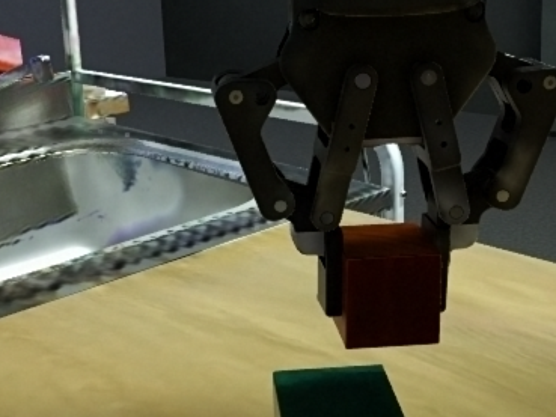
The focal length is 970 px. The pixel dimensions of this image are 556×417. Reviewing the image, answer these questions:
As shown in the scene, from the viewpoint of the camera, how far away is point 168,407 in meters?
0.517

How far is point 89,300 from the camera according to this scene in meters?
0.661

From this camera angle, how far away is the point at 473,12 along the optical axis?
373 millimetres

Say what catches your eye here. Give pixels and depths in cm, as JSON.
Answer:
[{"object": "orange block", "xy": [407, 316], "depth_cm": 39.9}]

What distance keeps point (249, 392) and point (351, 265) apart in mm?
168

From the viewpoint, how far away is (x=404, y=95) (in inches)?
14.88

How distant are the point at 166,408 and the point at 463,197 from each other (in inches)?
8.36

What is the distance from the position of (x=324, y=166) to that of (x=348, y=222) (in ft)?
1.404

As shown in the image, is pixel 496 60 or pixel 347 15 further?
pixel 496 60

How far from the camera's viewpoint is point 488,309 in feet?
2.062

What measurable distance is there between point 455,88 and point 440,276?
2.96 inches

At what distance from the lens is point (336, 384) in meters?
0.429

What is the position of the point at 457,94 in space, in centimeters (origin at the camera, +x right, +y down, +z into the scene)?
(6.9, -4.4, 38.0)

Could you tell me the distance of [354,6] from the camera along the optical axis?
34.3 centimetres

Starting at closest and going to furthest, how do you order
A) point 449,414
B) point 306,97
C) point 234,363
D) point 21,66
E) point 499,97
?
point 306,97, point 499,97, point 449,414, point 234,363, point 21,66

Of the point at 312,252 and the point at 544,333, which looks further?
the point at 544,333

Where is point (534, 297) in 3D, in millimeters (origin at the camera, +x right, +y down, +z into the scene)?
(164, 57, 645)

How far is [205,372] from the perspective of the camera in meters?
0.554
